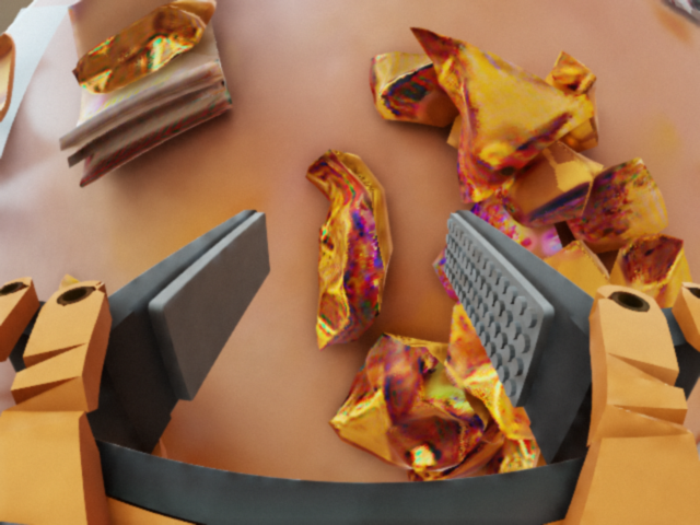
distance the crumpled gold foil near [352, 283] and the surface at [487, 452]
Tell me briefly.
roughly 5.4 inches
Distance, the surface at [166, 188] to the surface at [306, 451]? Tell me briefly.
I get 7.2 inches.
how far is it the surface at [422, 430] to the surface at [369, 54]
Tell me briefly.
The distance is about 8.7 inches.
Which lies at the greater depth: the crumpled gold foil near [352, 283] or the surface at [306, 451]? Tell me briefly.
Looks like the surface at [306, 451].
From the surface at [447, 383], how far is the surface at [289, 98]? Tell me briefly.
roughly 7.0 inches
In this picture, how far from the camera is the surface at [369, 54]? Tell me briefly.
The depth is 7.5 inches.
